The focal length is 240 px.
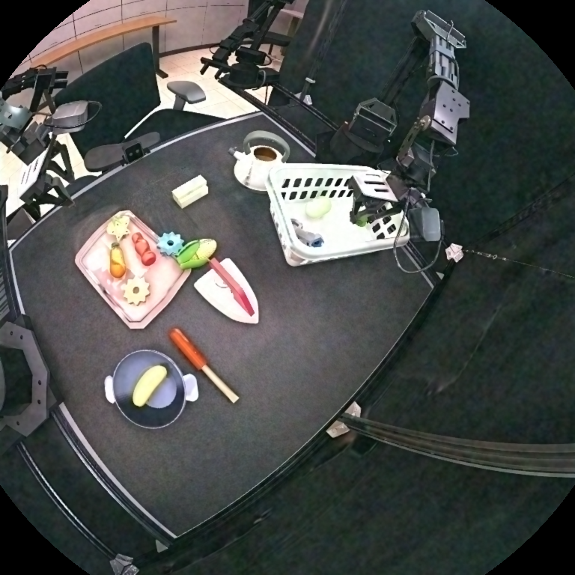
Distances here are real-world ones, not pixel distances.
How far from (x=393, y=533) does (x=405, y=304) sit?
1.551 ft

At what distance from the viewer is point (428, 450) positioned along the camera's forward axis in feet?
0.580

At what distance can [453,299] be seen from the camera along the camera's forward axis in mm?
464

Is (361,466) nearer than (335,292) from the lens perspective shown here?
Yes

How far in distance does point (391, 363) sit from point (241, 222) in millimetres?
420

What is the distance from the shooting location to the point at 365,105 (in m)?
0.421

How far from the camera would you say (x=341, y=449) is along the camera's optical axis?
318 mm

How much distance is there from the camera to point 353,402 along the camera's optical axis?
0.394 metres

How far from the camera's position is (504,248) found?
406 millimetres

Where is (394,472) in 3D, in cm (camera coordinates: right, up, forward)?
(12.5, -21.6, 20.3)

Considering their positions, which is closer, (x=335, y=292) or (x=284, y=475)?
(x=284, y=475)

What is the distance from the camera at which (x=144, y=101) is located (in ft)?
2.272

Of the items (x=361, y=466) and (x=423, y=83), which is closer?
(x=361, y=466)

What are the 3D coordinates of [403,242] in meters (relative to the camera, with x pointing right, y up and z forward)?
(0.230, 0.088, 0.431)

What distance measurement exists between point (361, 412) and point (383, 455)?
5.88 inches

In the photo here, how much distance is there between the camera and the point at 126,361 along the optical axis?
1.001ft

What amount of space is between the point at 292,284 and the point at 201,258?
17.5 centimetres
